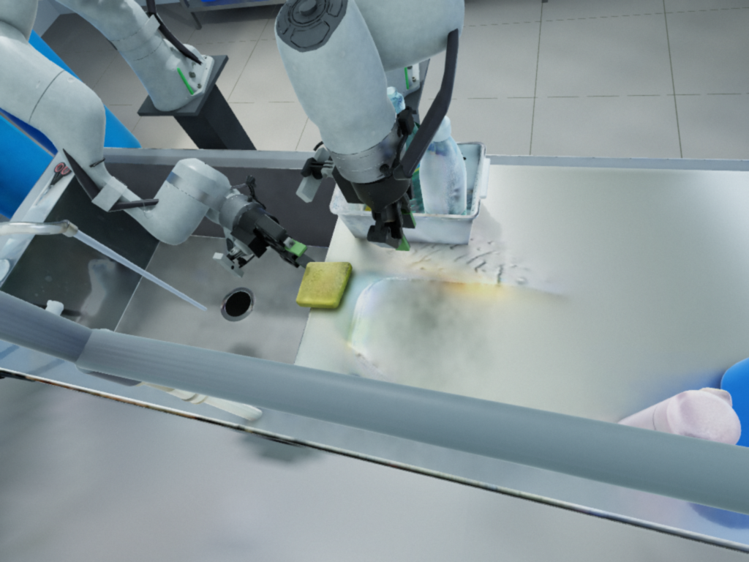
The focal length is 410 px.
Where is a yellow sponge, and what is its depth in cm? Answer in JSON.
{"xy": [332, 280], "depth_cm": 76.9}
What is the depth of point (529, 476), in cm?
45.5
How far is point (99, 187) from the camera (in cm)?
74.1
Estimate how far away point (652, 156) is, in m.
1.801
